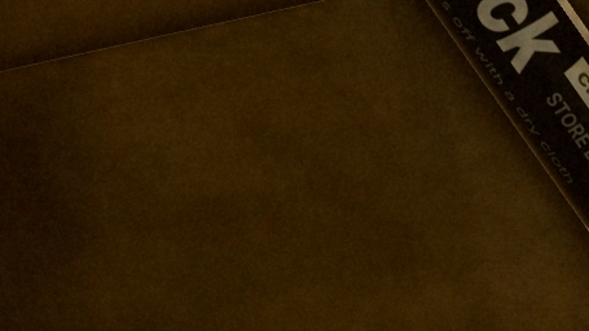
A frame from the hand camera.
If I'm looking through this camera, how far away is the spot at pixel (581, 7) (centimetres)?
19.2
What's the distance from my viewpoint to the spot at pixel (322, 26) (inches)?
7.7
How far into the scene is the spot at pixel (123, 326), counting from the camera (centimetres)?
21.6
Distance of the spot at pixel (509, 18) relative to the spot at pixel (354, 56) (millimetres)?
31
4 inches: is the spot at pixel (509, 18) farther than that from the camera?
Yes
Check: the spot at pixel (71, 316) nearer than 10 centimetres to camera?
No
